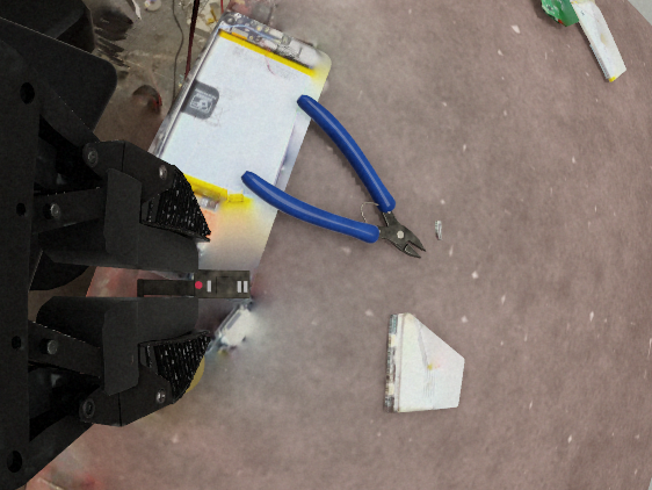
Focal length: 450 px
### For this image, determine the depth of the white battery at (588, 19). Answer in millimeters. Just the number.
389

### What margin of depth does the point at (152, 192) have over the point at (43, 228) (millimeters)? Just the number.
52

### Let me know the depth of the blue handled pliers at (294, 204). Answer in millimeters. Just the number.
245

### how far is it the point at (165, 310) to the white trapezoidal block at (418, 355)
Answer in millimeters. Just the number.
173

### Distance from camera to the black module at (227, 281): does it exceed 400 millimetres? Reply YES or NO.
NO

